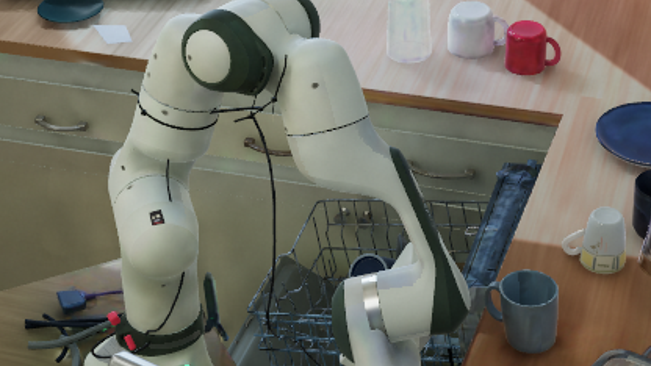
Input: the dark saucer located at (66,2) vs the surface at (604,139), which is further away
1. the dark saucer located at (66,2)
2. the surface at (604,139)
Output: 1
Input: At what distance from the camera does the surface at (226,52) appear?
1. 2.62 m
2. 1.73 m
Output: 2
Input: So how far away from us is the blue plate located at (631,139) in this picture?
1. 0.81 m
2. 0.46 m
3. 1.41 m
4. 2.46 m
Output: 4
